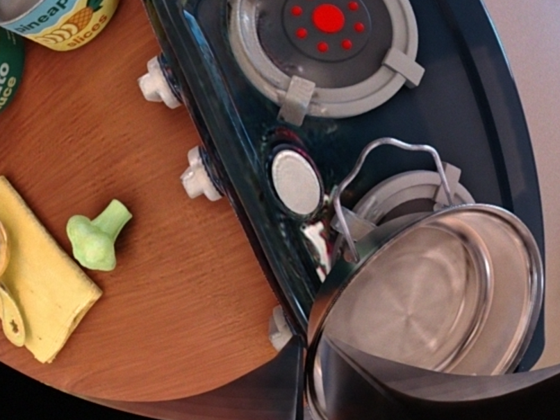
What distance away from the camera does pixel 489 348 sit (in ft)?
0.344

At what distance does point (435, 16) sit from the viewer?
0.111m

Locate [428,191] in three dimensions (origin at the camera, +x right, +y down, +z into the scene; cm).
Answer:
(6.5, -0.7, 12.3)

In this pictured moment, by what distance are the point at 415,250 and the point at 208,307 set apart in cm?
12.4

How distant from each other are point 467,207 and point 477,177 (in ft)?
0.226

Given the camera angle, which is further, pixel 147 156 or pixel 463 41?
pixel 147 156

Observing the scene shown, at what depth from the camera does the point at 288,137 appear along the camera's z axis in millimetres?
118

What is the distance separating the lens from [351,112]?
11.2 centimetres

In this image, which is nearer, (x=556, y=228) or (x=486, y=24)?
(x=486, y=24)

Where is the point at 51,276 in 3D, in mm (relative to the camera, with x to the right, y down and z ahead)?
(-145, 44, 153)

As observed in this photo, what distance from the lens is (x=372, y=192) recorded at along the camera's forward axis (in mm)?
122

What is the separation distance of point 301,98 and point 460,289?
0.105 metres

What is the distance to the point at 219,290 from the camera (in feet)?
0.569

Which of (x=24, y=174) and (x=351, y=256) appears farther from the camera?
(x=24, y=174)

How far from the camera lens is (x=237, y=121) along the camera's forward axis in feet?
0.371

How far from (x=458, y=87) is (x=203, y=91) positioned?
115 mm

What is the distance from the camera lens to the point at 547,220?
1028 mm
